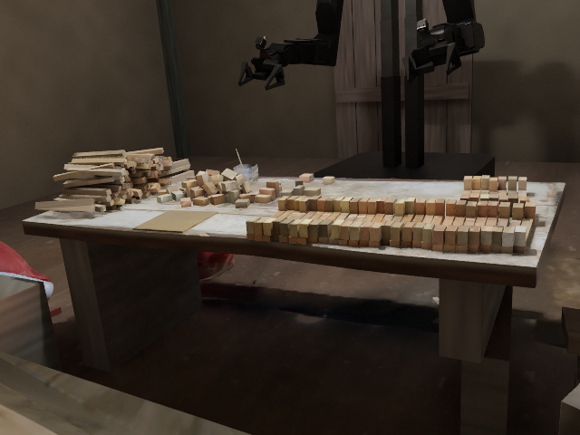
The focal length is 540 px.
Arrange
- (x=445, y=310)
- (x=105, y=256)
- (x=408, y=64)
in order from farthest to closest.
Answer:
(x=408, y=64) > (x=105, y=256) > (x=445, y=310)

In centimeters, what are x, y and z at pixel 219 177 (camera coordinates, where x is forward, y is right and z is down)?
(126.7, -16.3, -9.4)

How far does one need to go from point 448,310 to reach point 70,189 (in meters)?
0.897

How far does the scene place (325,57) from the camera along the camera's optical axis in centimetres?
199.0

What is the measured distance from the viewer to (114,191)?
1.257 m

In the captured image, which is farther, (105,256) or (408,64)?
(408,64)

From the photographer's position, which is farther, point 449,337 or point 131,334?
point 131,334

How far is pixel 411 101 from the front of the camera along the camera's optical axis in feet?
6.726

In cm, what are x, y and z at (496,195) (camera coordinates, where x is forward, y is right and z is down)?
(100.7, 38.1, -4.1)

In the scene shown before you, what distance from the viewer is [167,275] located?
1481 millimetres

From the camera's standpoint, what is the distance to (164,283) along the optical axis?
1.473m

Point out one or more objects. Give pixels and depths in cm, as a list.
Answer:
- tan sheet (169,222): 111.4 cm

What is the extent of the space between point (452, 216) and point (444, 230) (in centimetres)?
14.8

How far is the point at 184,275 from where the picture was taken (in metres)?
1.547

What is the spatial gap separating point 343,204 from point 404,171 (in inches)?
42.63

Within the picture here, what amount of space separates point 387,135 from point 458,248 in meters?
1.355

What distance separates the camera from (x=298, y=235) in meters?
0.933

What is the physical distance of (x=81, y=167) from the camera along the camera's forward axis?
1.283 m
